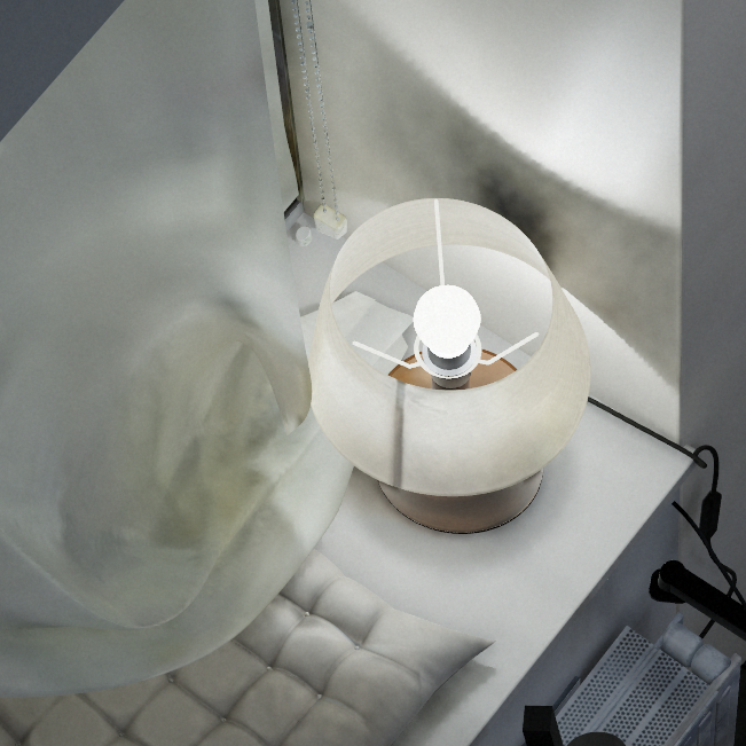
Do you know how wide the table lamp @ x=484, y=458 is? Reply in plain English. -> Width-wise, the table lamp @ x=484, y=458 comes in at 0.27m.
